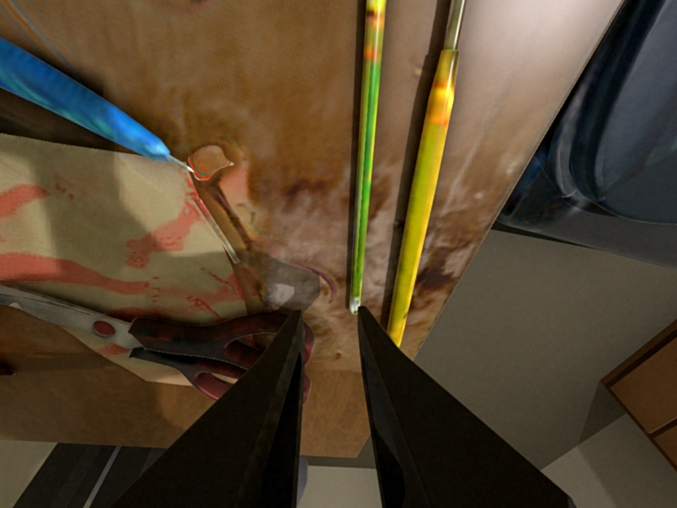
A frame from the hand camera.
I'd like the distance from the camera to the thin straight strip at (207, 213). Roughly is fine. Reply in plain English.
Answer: The camera sees the thin straight strip at (207, 213) at a depth of 11 cm.
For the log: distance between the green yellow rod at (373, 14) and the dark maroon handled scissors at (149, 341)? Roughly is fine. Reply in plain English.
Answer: The real-world distance between the green yellow rod at (373, 14) and the dark maroon handled scissors at (149, 341) is approximately 16 cm.
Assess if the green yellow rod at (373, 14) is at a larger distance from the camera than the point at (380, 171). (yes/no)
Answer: no
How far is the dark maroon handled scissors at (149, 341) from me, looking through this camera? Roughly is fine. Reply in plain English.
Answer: From the lens, the dark maroon handled scissors at (149, 341) is about 14 cm away.
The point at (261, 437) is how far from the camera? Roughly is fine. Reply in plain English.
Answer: The camera is separated from the point at (261, 437) by 5 cm.
